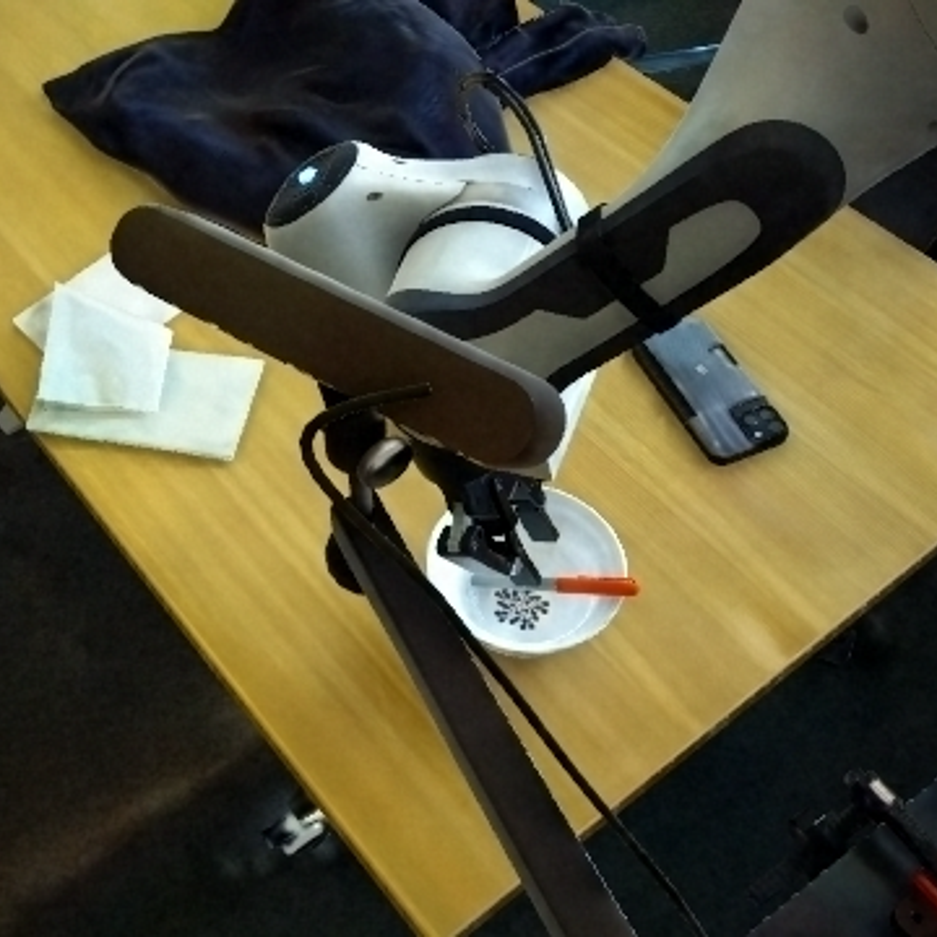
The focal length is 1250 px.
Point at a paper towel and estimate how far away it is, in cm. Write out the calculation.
Location: (87, 334)
Opposite edges: (47, 345), (166, 364)
Apparent size = √((166 - 47)² + (364 - 345)²) = 121 px
Actual size ≈ 10.9 cm
Depth = focal length · actual size / apparent size = 1250 · 10.9 / 121 = 112.6 cm
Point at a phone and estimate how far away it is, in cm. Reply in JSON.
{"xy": [722, 428], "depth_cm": 104.9}
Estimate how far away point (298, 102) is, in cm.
127.5
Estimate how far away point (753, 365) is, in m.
1.101
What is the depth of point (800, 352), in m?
1.105
